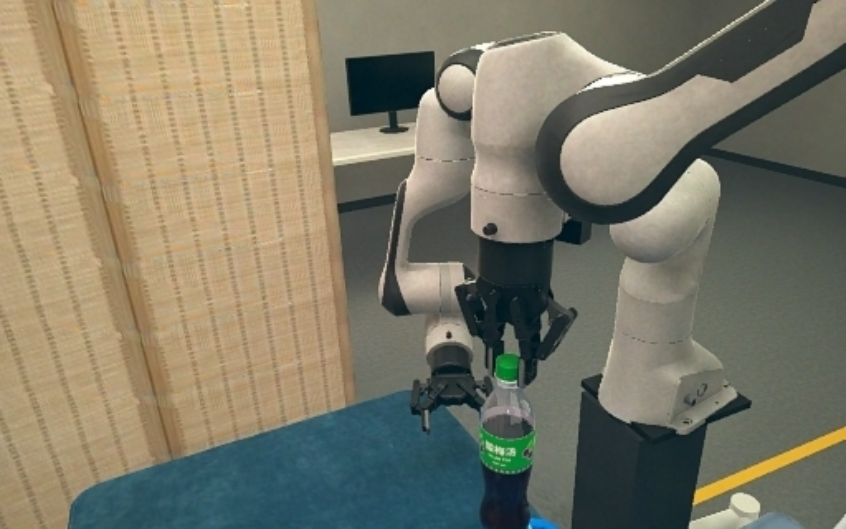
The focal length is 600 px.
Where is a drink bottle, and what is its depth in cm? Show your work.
Pixel: (509, 506)
Opposite edges: (479, 450), (533, 450)
Size in pixels = 533 - 479 = 54 px
True size ~ 6.0 cm
Distance from the camera = focal length * true size / size in pixels = 600 * 6.0 / 54 = 66.7 cm
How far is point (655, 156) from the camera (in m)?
0.405
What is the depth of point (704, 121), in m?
0.394
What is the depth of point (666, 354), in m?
0.890
